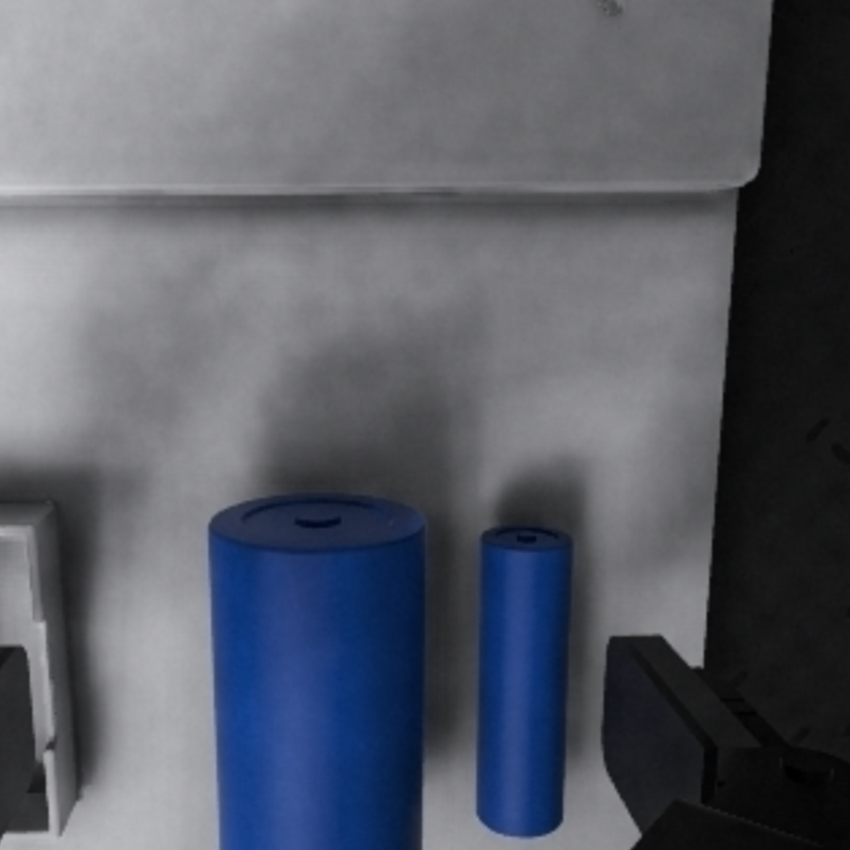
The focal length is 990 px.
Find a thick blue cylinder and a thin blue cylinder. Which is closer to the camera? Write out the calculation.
Thick blue cylinder: pixel (342, 632), depth ≈ 13.6 cm
Thin blue cylinder: pixel (529, 778), depth ≈ 16.1 cm
Depths: 13.6 < 16.1
Closer: thick blue cylinder
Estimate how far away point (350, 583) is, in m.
0.135
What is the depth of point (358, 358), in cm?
16.1
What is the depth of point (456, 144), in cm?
14.1
